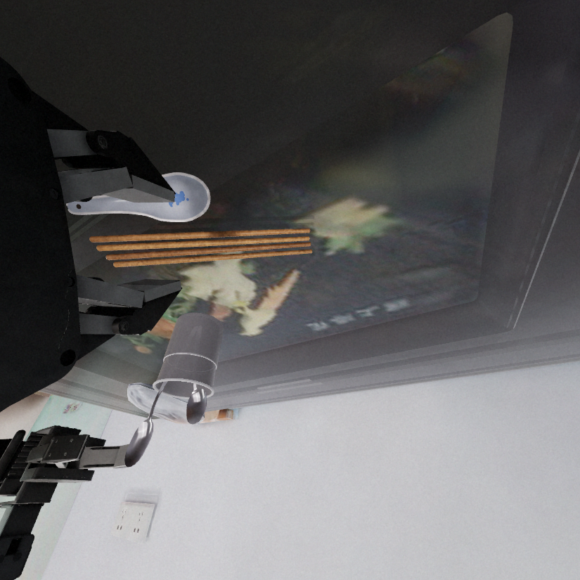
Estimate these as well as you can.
Guess how far the wooden chopstick at x=228, y=233 is from the lens. Use inches. 9.4 inches or so.
How far back from the lens is the metal spoon at x=200, y=403? Use inches. Approximately 10.9 inches.
Guess how far the grey cup at x=195, y=329 is from the lens. Use inches. Looks like 12.6 inches.
Need the farther of the spot at x=3, y=403 and the spot at x=114, y=166 from the camera. That would be the spot at x=114, y=166.
Now determine: the spot at x=50, y=285 or the spot at x=125, y=293, which is farther from the camera? The spot at x=125, y=293 lies farther out.
